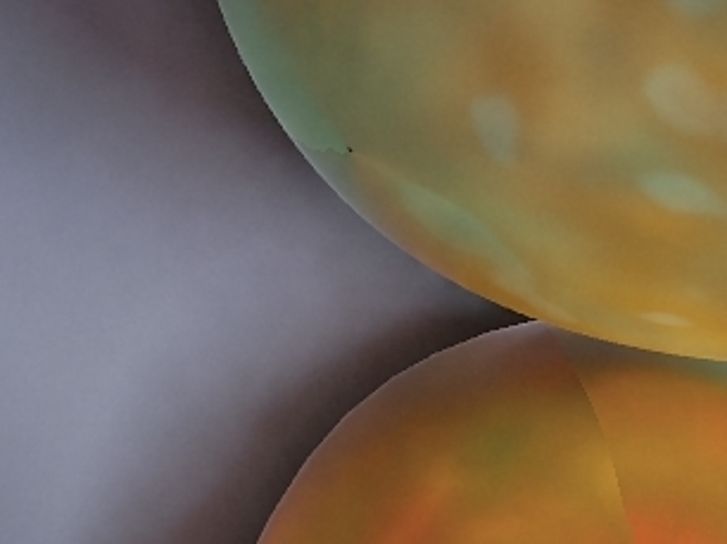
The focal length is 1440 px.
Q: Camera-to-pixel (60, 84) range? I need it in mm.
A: Around 75 mm
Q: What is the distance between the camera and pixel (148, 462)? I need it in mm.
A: Around 82 mm
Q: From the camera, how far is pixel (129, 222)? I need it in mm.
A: Around 78 mm
